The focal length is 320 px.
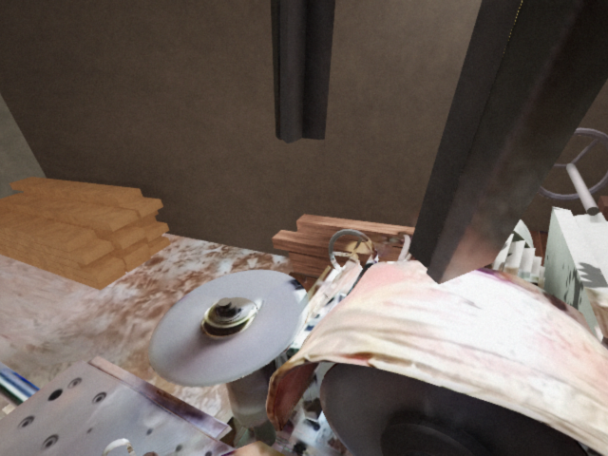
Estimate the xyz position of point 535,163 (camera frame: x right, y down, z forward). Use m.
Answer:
(0.045, -0.012, 0.059)

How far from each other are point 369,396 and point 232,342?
0.998 feet

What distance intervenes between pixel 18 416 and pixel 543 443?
63.8cm

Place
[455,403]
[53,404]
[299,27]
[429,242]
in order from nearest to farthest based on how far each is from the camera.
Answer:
[429,242]
[299,27]
[455,403]
[53,404]

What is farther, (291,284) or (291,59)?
(291,284)

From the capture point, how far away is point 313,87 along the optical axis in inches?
5.29

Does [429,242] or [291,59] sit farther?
[291,59]

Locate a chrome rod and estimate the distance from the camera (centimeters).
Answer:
(11, 380), 63.9 centimeters

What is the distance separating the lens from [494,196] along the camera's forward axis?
5.9cm

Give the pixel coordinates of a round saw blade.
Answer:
(197, 348)

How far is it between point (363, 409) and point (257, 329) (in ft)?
0.943

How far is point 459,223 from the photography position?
6.3cm

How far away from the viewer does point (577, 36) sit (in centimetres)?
4.2

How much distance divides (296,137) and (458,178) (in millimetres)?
94

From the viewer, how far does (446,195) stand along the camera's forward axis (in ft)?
0.215

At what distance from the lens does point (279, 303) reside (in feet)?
1.836

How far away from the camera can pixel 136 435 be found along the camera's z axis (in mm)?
421

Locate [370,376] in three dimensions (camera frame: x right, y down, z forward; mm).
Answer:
(48, 108, 226)

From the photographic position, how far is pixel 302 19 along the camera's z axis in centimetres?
11.9
